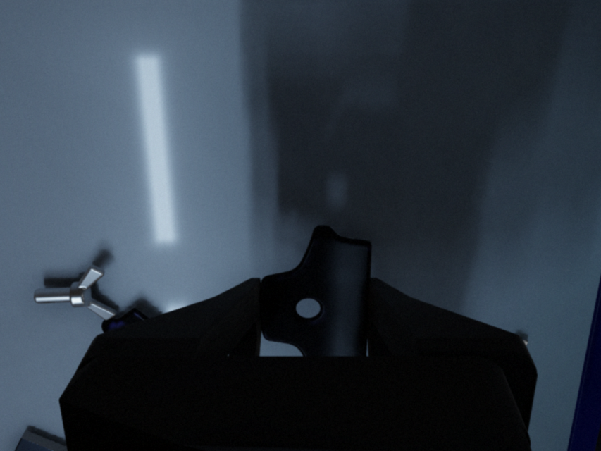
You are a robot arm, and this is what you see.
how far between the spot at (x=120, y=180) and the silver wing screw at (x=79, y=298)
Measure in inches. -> 1.6 in.
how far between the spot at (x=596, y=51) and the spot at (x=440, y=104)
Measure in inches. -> 1.8 in.
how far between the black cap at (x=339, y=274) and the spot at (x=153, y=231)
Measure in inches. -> 2.6 in.
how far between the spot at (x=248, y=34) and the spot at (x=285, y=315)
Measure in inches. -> 3.1 in.
